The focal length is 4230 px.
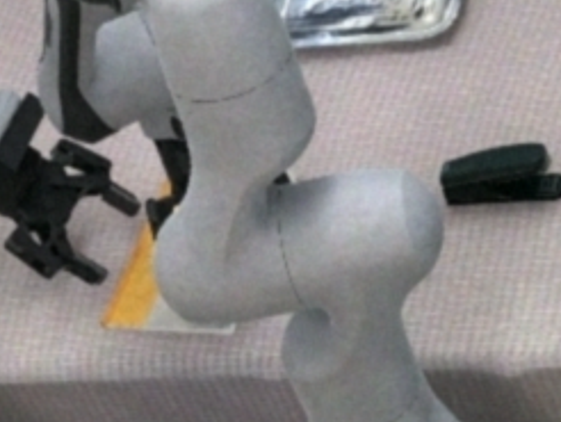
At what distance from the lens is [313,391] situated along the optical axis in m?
3.72

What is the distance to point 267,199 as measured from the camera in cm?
362.1

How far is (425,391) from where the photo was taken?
3.78 metres

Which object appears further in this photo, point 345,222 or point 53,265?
point 53,265

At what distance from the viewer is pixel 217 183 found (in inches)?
140.41

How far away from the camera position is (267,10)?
350.4 cm

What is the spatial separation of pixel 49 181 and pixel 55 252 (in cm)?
7.1

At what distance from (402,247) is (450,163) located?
51.8cm

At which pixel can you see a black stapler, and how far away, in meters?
(527, 179), 4.097 meters

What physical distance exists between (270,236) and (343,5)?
79.8 centimetres

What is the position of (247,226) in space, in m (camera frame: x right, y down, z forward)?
(-0.028, 0.014, 3.588)

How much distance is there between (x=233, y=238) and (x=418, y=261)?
0.16 meters

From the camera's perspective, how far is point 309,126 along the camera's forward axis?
3.56 meters

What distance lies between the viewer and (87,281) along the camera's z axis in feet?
13.68

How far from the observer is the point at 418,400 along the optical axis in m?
3.76

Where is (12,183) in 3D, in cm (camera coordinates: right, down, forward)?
(-26.3, -2.7, 414.6)
